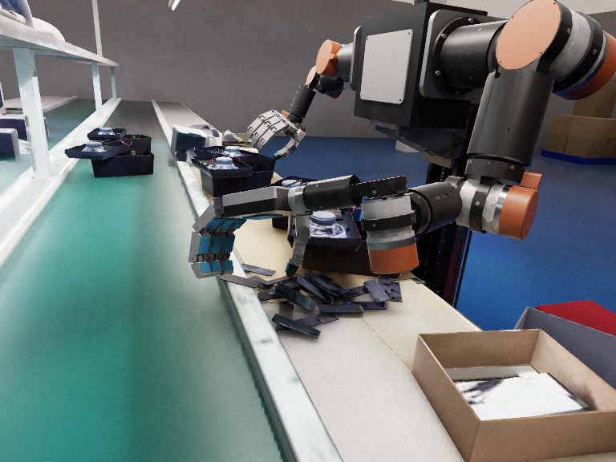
d(the dark cover plate @ (x=242, y=281), point (x=435, y=353)) (cm): 38
point (x=330, y=335)-the dark cover plate @ (x=242, y=281) closer to camera: point (x=330, y=335)
depth at point (x=134, y=330) (cm): 68
depth separation point (x=346, y=419) to point (x=253, y=272) (cm): 37
